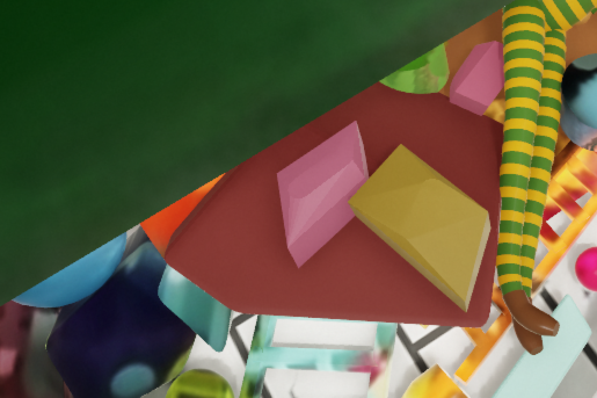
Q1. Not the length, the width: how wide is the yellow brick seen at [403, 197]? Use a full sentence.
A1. From the image, the width of the yellow brick seen at [403, 197] is estimated at 0.038 m.

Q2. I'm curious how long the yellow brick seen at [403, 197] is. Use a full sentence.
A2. The actual length of the yellow brick seen at [403, 197] is close to 0.058 m.

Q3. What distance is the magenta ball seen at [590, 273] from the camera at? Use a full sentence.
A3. The depth at the magenta ball seen at [590, 273] is 0.334 m.

